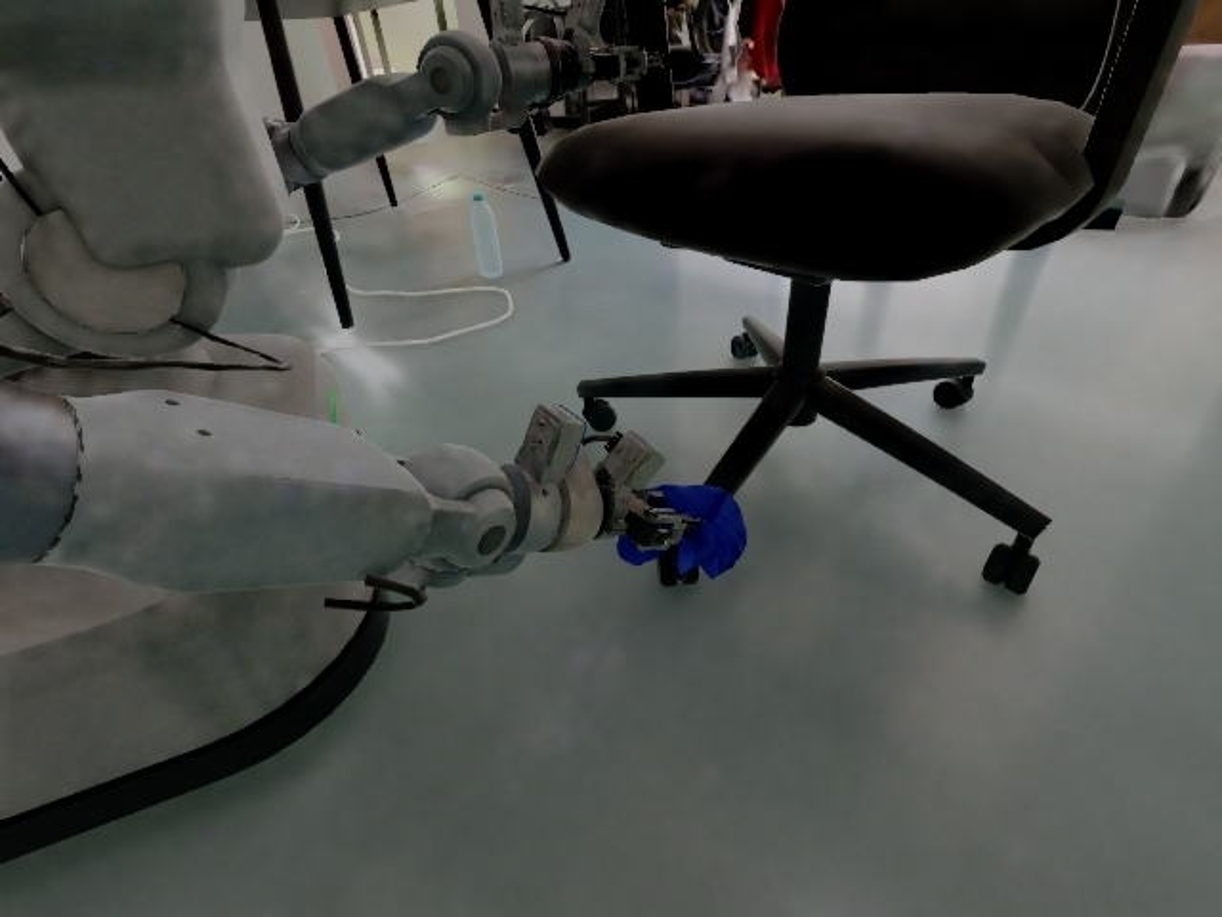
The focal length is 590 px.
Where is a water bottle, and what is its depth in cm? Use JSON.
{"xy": [489, 266], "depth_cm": 171.2}
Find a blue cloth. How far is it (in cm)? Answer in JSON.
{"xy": [718, 556], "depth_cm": 63.6}
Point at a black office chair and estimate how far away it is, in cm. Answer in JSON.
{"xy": [875, 172], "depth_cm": 40.7}
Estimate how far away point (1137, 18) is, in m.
0.430
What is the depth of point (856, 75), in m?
0.869
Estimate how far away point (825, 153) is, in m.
0.441
